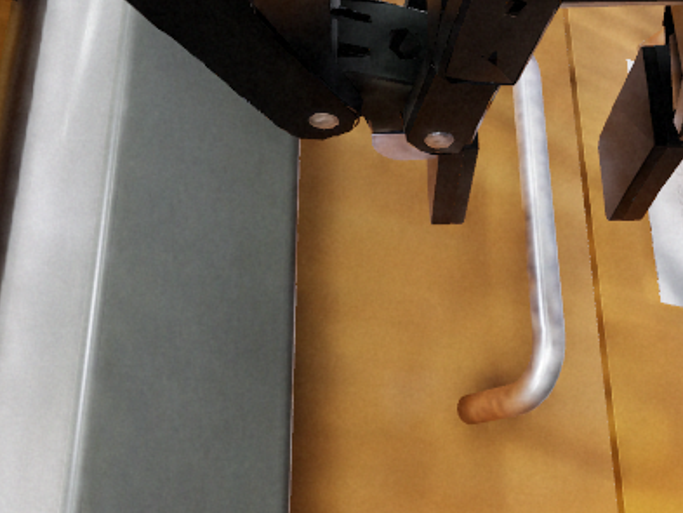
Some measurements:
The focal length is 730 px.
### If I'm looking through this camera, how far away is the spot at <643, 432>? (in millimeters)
222 mm

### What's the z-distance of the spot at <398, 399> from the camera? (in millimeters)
181 mm

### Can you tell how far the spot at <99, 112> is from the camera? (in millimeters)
150 mm

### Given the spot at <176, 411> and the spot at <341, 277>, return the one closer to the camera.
the spot at <176, 411>

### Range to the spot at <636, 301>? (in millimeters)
239 mm

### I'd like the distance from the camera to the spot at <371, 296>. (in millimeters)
186 mm

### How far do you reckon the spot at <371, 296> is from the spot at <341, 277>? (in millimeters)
9 mm

